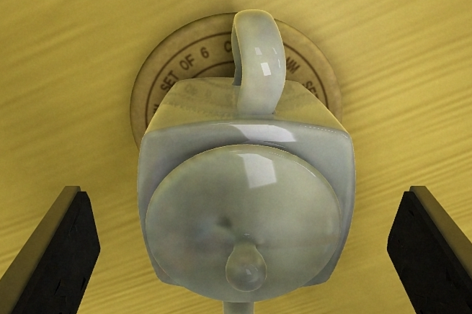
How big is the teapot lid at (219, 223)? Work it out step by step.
Physical size ≈ 5.4 cm
Endpoints: (145, 223), (341, 223)
Size in the image = 341 − 145 = 196 px
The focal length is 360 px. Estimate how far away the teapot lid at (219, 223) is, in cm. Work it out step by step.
Depth = focal length × physical size ÷ size in the image = 360 × 5.4 ÷ 196 = 9.9 cm
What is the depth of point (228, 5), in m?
0.151
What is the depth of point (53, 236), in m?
0.085
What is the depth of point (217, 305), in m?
0.222
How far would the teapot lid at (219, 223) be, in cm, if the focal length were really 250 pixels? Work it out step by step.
Depth = focal length × physical size ÷ size in the image = 250 × 5.4 ÷ 196 = 6.9 cm
